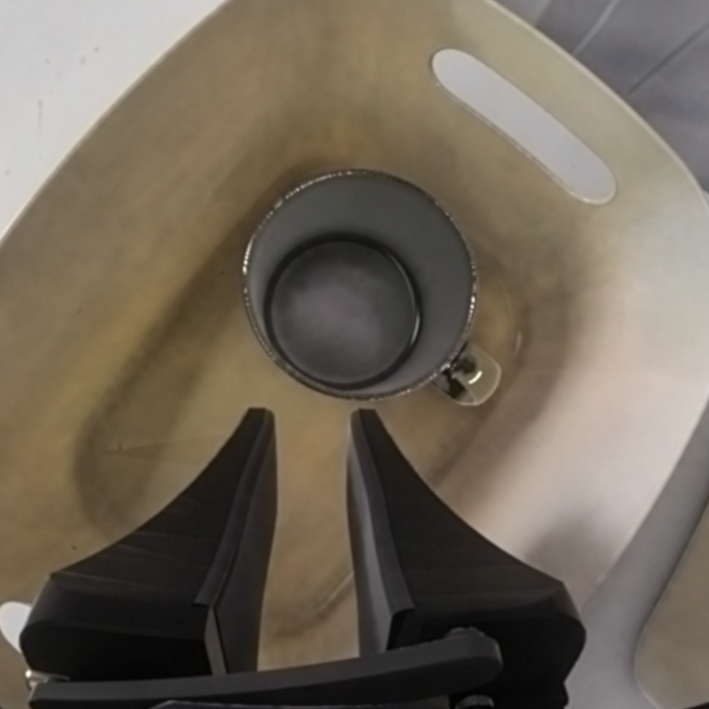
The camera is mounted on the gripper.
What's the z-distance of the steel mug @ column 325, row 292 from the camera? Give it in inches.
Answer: 10.7 inches
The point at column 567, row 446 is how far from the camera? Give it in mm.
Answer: 191 millimeters
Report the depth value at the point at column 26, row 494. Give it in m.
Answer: 0.199 meters
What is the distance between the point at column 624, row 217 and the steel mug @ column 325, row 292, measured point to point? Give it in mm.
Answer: 142 millimeters
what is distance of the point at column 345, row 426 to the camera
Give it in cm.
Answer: 27.1 centimeters
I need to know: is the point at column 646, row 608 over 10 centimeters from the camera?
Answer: Yep
